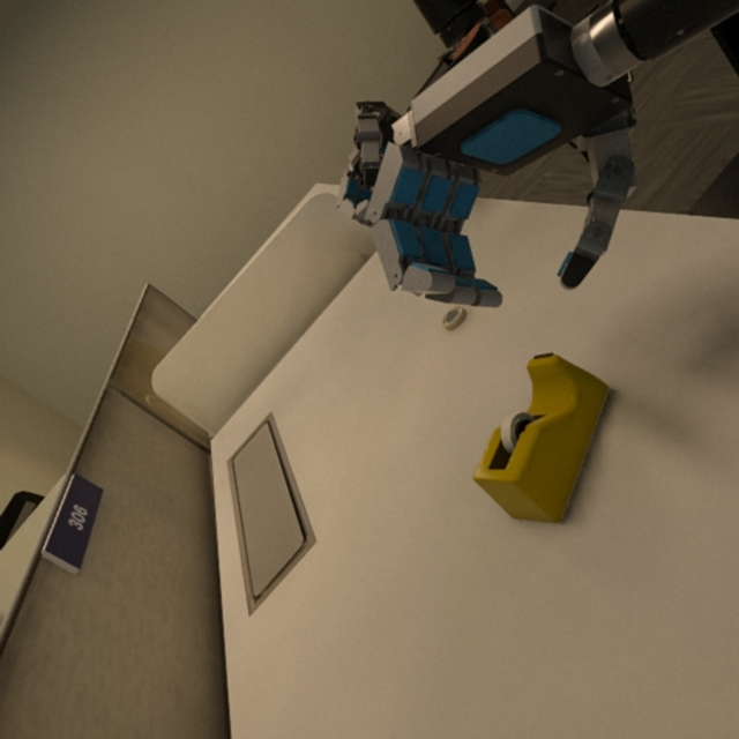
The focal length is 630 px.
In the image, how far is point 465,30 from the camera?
3.934ft

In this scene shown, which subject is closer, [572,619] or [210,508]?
[572,619]

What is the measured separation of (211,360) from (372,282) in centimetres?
41.3

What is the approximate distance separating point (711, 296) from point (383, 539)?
1.395 feet

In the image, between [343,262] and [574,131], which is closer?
[574,131]

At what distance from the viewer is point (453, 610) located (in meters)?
0.578

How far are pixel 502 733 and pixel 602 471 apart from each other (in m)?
0.225

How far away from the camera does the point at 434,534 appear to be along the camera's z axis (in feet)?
2.182

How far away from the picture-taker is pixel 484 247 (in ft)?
3.374

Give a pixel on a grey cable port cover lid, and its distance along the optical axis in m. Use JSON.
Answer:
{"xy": [266, 522], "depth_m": 0.980}

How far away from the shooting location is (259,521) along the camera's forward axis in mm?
1001

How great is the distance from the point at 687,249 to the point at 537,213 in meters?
0.341

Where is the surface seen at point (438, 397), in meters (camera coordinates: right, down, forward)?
(0.091, 0.038, 0.836)

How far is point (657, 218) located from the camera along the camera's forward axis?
2.383ft

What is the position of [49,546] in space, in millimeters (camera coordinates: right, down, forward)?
(-395, 218, 775)

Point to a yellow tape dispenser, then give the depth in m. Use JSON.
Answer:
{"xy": [549, 478], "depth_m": 0.544}

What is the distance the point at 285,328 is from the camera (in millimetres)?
1455

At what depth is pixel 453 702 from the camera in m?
0.514

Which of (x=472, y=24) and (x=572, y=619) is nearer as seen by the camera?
(x=572, y=619)
